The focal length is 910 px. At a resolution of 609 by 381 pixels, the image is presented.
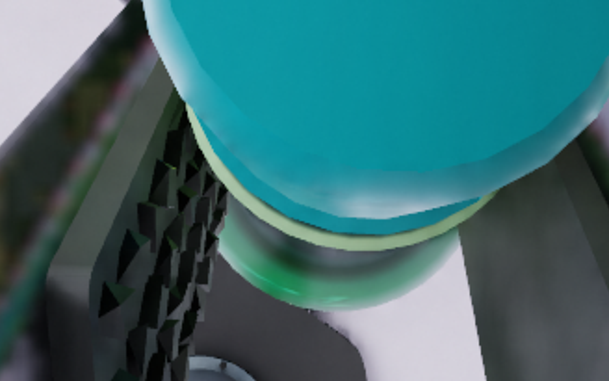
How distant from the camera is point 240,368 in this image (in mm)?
1294

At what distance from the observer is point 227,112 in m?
0.028

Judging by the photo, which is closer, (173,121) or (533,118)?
(533,118)

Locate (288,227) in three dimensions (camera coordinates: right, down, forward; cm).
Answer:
(-0.1, 0.2, 5.2)

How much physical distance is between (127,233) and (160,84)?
1.5 centimetres

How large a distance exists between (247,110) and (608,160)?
1.29 inches

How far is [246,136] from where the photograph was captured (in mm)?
28

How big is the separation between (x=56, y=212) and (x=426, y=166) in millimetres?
24

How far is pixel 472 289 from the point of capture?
0.268 feet

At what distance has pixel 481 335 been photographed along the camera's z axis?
76 millimetres

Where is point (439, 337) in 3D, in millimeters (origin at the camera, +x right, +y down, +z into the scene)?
(197, 214, 1328)

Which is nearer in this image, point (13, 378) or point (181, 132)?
point (13, 378)

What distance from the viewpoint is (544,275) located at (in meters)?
0.055

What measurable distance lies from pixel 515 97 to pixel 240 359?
4.283 feet

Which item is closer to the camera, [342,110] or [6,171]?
[342,110]

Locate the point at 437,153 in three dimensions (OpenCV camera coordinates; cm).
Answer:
(0.4, -0.1, 2.7)

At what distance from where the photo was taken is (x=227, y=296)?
4.290 feet

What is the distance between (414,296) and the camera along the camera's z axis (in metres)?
1.329

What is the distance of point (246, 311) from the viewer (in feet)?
4.288
